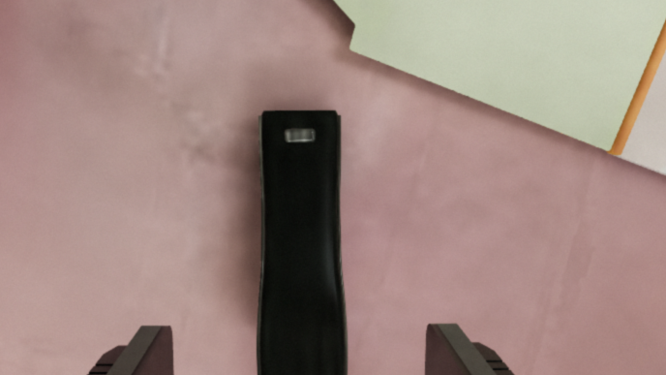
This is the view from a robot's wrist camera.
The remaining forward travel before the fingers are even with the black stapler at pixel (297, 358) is fifty millimetres.
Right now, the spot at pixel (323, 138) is eighty-five millimetres from the gripper tips.
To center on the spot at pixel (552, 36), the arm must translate right.
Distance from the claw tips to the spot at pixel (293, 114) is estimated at ninety-two millimetres.
